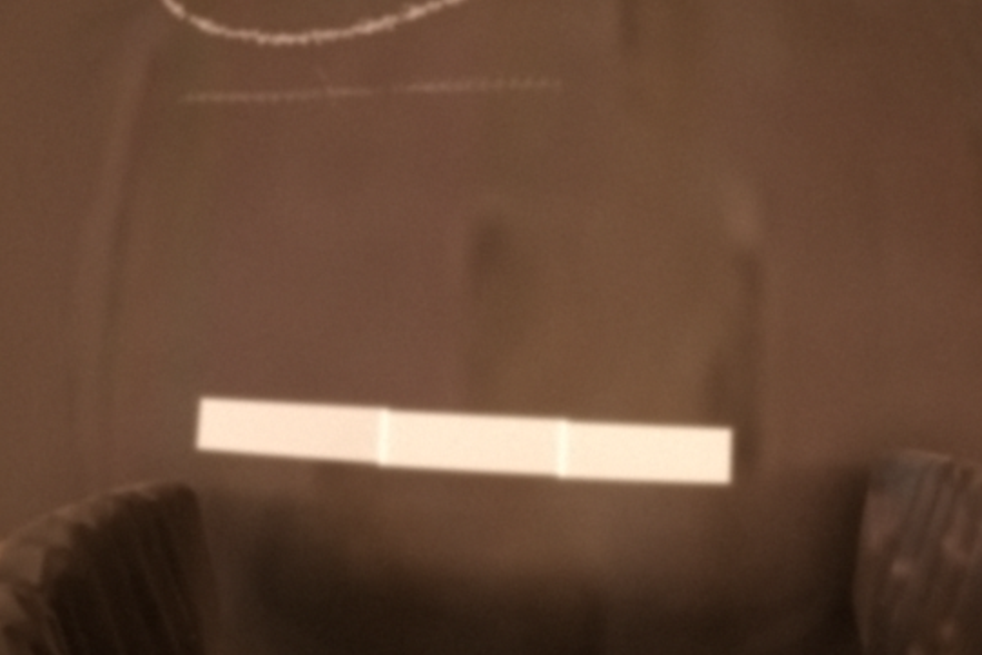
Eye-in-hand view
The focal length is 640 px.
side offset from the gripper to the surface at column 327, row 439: Left 1.3 in
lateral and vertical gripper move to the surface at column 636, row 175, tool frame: Right 0.6 in and up 2.0 in
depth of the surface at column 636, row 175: 4.0 in
